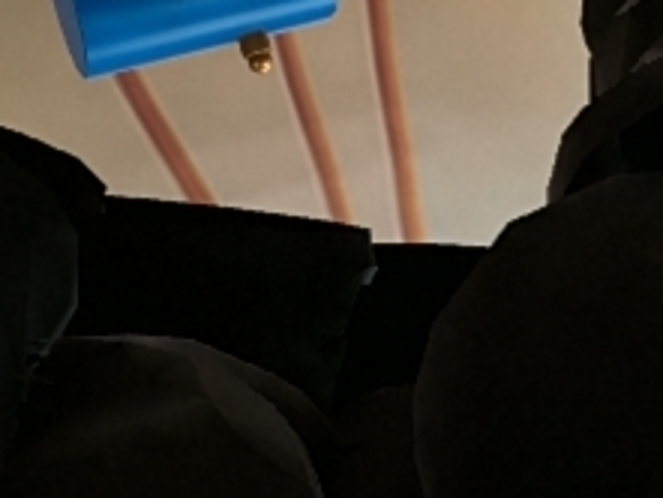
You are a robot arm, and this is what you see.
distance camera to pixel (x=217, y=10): 23.1 cm
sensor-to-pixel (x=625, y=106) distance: 6.3 cm
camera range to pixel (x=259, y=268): 7.3 cm
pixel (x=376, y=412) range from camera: 7.5 cm
